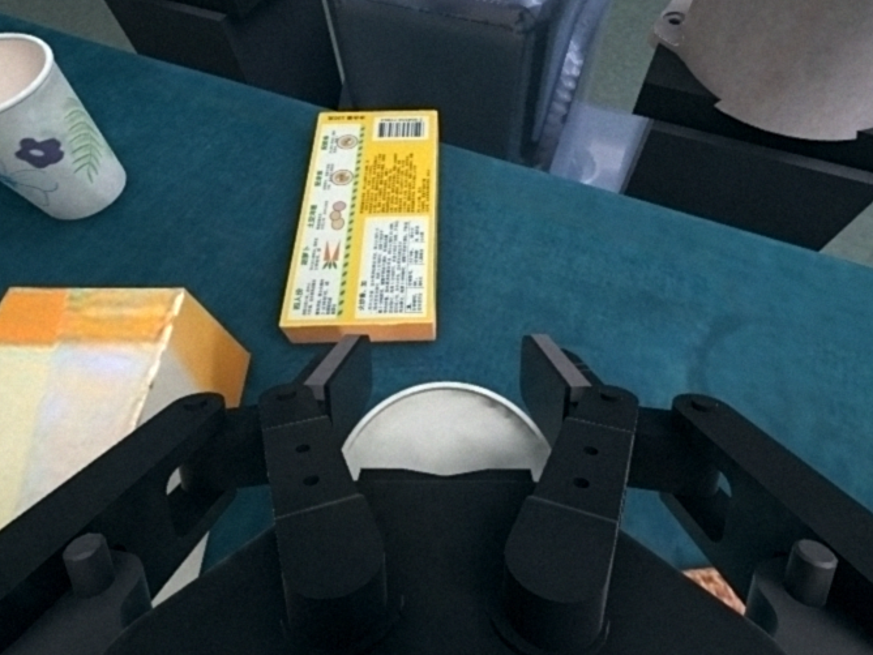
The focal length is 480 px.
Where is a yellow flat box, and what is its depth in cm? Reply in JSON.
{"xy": [390, 213], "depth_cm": 26.7}
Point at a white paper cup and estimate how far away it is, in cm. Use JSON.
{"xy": [20, 102], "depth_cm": 23.6}
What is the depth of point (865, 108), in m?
0.271
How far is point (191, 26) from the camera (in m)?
0.431
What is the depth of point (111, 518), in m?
0.078
